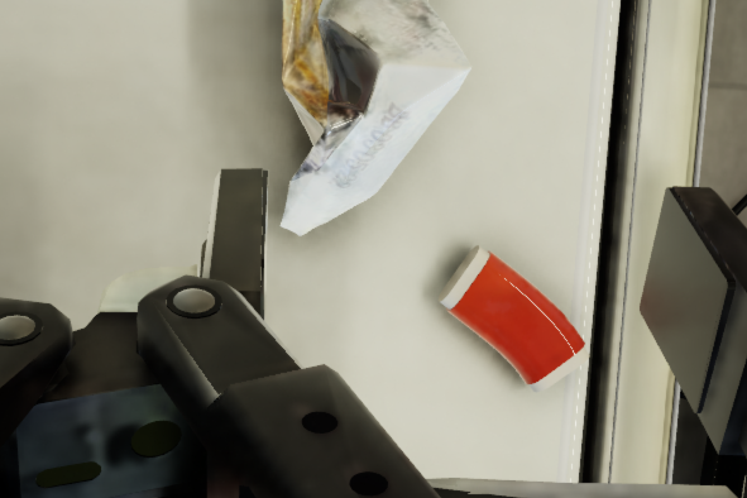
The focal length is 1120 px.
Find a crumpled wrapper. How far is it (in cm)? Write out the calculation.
Pixel: (401, 53)
Endpoints: (288, 96), (452, 97)
Apparent span = √((452 - 288)² + (97 - 96)²) = 164 px
Physical span ≈ 3.0 cm
Distance = focal length · physical span / apparent span = 1120 · 3.0 / 164 = 20.5 cm
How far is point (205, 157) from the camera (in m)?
0.24
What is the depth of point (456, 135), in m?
0.24
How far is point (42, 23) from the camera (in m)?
0.24
